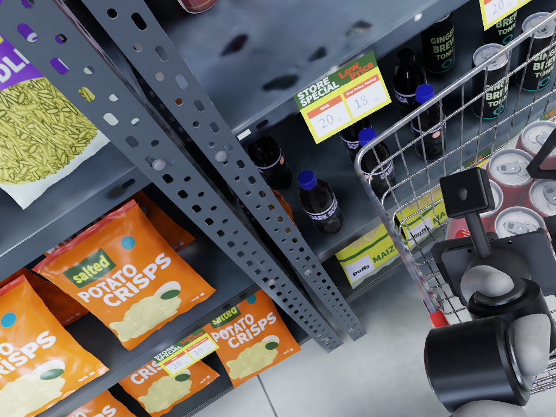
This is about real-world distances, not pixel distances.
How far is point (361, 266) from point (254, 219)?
0.429m

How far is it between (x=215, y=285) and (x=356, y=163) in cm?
40.0

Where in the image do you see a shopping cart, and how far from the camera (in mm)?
(439, 318), 514 mm

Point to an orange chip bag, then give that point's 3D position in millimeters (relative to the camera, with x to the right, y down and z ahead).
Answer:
(101, 275), at (-270, 103, 790)

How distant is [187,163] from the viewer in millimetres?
596

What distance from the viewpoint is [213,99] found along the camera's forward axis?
62.3 cm

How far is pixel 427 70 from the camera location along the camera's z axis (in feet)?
3.332

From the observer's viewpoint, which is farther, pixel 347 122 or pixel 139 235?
pixel 139 235

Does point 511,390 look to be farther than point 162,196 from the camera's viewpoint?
No

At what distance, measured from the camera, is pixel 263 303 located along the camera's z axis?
114.4 cm

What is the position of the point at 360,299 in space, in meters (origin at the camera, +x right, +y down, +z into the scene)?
(0.218, 0.242, 1.363)

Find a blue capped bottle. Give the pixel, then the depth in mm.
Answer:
[325,220], 853 mm

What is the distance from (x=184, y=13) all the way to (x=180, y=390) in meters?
0.881

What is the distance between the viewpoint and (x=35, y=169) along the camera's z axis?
0.564 meters

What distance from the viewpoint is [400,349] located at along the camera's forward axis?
1.273m

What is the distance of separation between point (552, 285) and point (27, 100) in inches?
21.35

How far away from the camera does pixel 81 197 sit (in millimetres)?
570

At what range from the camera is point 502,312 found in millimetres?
393

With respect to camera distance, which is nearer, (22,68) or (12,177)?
(22,68)

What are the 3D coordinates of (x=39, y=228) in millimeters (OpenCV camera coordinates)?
(-264, 22, 569)
